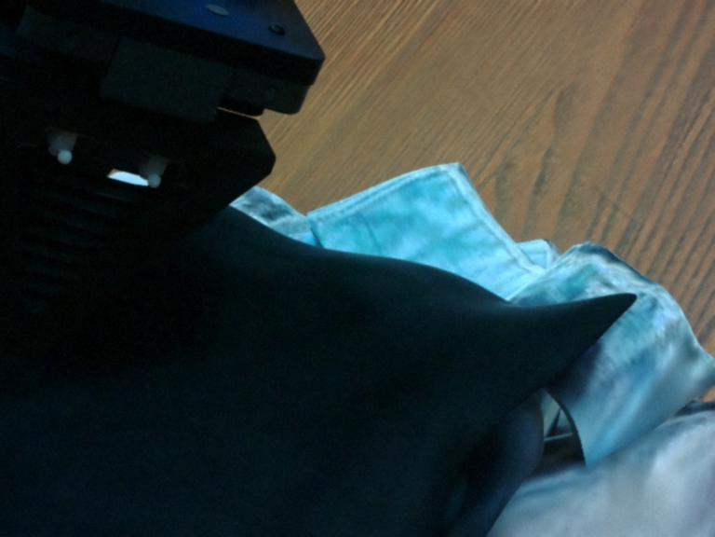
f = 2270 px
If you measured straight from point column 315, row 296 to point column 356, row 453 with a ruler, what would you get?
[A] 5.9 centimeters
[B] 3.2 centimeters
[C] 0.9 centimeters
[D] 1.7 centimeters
A

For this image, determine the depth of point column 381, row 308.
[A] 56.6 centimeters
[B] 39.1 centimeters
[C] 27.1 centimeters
A

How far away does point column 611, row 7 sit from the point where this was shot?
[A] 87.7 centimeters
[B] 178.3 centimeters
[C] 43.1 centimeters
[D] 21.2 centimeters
A

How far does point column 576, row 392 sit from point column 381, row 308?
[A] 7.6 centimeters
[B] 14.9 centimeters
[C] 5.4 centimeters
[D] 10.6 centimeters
C

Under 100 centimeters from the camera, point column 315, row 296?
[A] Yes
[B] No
A

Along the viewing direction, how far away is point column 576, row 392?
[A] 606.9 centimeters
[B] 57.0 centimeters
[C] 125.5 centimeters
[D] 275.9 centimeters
B

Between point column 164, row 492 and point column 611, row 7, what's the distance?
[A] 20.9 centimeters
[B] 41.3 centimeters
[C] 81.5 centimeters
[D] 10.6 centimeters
B

